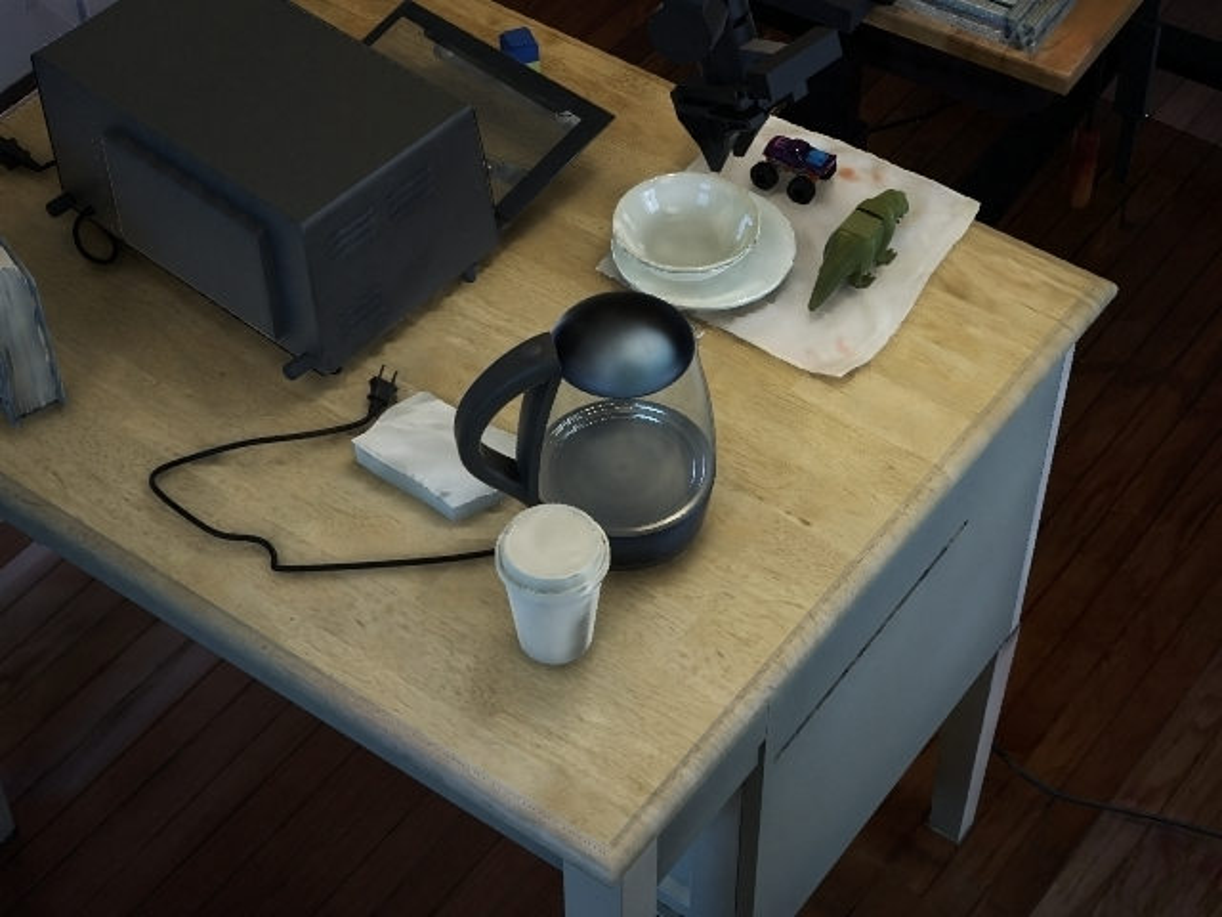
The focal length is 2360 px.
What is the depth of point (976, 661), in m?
2.500
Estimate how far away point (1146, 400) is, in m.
3.349
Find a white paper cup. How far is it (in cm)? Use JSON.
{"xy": [547, 642], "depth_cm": 188.1}
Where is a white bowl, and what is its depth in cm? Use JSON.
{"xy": [669, 232], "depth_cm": 223.0}
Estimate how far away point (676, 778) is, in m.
1.836
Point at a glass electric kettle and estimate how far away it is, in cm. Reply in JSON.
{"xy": [627, 457], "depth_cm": 186.7}
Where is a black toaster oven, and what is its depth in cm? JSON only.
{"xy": [422, 161], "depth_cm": 205.1}
